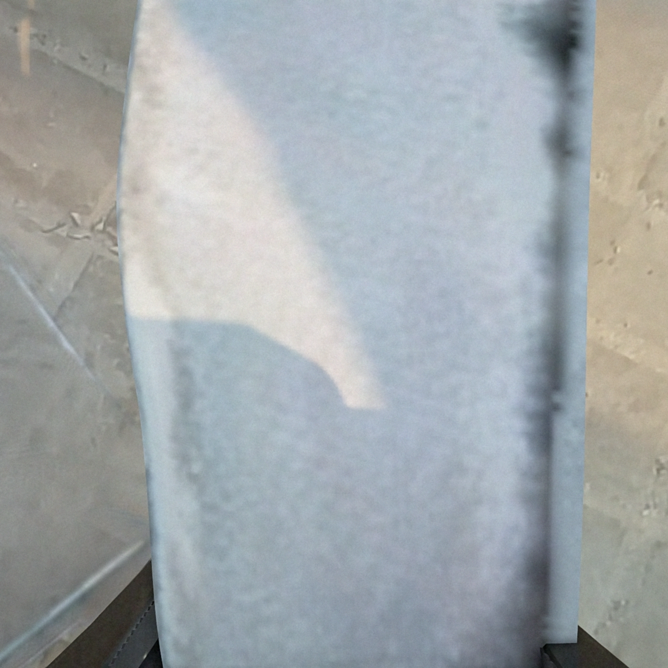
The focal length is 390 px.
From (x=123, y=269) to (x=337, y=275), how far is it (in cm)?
3.6

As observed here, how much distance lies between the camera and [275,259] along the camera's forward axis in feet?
0.209

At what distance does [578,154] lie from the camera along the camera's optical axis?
0.065 m

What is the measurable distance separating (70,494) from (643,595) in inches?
15.03

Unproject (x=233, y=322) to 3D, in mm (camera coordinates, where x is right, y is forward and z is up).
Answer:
(-16, 63, 2)

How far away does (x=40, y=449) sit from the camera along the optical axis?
0.801 feet

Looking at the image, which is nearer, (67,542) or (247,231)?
(247,231)

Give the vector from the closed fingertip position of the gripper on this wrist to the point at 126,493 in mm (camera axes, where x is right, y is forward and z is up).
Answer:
(-130, 153, -50)

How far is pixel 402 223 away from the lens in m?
0.064

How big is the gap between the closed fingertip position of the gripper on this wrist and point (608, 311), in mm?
287

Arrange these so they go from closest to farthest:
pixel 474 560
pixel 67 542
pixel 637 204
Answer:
pixel 474 560 < pixel 67 542 < pixel 637 204

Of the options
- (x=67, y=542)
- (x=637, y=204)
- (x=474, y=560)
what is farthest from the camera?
(x=637, y=204)

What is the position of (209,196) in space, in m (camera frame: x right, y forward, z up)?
(-0.021, 0.065, 0.023)

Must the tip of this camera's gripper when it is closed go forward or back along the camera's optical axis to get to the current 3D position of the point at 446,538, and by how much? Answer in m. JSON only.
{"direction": "back", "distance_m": 0.034}

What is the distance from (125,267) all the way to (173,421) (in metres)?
0.027

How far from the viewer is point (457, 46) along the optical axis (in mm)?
67

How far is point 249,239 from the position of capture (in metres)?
0.064

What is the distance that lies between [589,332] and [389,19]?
28.2 cm

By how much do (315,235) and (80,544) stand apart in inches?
10.82

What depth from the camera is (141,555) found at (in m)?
0.242

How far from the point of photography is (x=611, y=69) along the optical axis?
0.305m

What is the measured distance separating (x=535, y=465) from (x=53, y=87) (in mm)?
362

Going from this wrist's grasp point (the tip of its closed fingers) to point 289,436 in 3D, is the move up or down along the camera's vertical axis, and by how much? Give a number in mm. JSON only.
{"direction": "up", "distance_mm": 34}

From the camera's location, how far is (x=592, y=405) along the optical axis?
0.276 m

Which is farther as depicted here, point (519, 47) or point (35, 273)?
point (35, 273)

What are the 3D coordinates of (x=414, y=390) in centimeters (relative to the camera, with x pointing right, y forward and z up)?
(1.3, 6.1, -0.9)

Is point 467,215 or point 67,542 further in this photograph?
point 67,542
